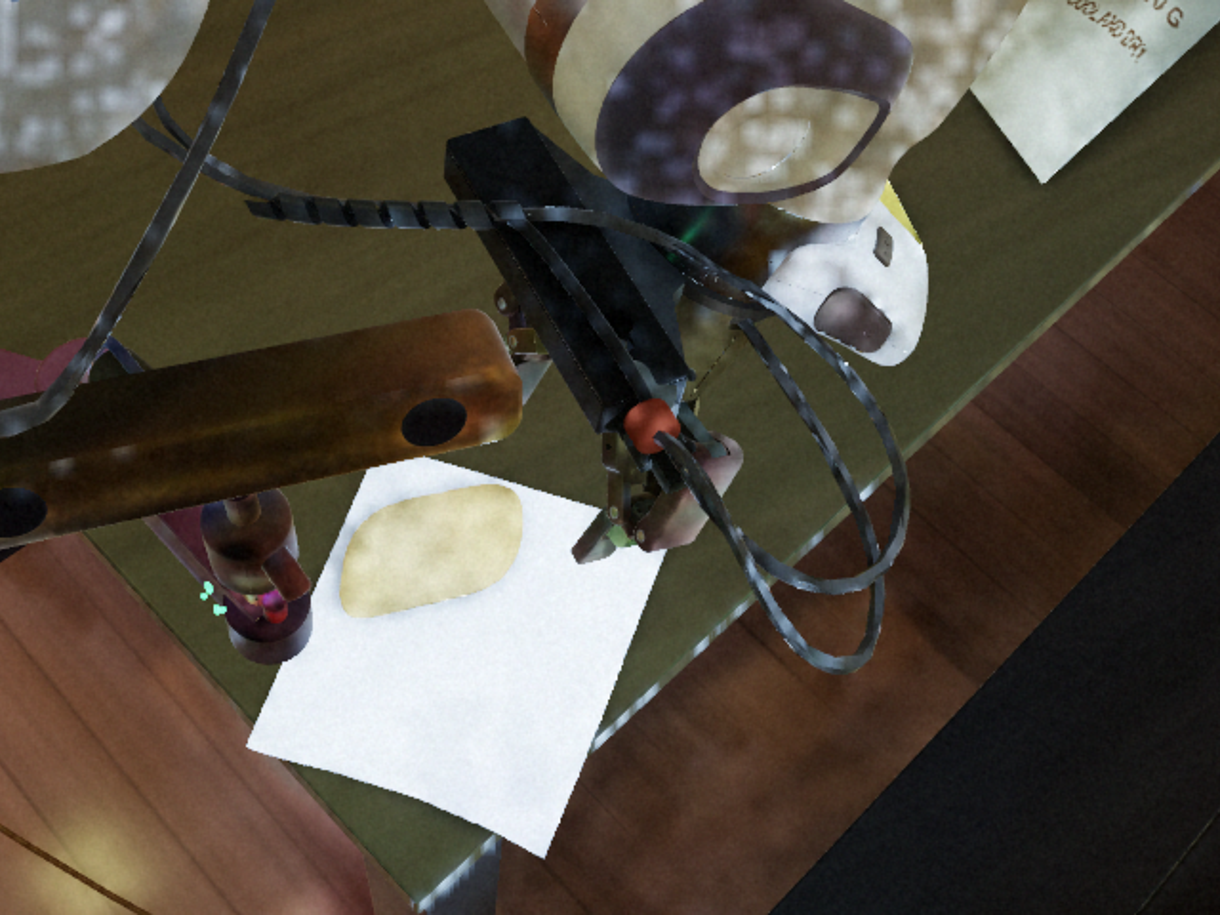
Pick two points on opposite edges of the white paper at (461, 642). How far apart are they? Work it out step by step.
Actual span ≈ 16.2 cm
Edges: (316, 587), (607, 699)
Span in pixels = √((607 − 316)² + (699 − 587)²) = 312 px
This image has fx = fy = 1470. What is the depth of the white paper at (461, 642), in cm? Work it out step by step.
Depth = focal length × actual span ÷ span in pixels = 1470 × 16.2 ÷ 312 = 76.3 cm
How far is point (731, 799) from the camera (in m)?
1.48
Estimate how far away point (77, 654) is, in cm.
151.9
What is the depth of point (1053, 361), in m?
1.78
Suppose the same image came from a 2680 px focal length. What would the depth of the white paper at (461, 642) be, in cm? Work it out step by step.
Depth = focal length × actual span ÷ span in pixels = 2680 × 16.2 ÷ 312 = 139.2 cm
